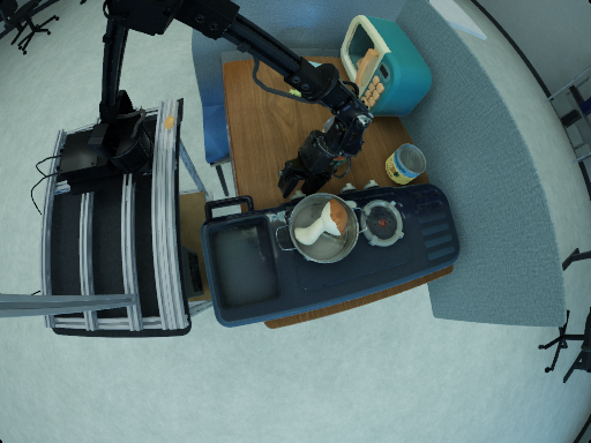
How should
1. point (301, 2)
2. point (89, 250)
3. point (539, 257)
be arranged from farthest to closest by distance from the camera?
point (301, 2) → point (89, 250) → point (539, 257)

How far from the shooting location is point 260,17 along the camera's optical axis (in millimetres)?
509

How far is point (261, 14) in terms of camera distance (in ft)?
1.659

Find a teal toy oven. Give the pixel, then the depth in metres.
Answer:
[391,72], 0.385 metres

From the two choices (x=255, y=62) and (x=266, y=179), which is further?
(x=266, y=179)

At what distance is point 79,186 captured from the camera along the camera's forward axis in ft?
1.233

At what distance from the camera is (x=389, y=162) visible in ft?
1.553

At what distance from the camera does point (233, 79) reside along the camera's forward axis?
0.495 m

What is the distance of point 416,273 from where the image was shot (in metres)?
0.400

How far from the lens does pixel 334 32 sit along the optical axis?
1.852 ft

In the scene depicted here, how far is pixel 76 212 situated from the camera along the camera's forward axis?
0.406m

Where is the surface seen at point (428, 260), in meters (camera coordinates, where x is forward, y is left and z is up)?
(0.409, -0.240, -0.070)

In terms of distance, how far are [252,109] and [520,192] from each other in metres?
0.518

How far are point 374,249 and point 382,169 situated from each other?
0.616 feet

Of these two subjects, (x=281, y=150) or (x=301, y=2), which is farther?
(x=301, y=2)

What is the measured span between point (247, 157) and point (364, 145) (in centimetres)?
23.9

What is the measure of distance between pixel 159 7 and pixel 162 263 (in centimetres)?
37.2

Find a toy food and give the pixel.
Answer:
(335, 220)

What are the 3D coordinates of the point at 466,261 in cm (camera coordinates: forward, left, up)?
(43.0, -35.0, -8.1)
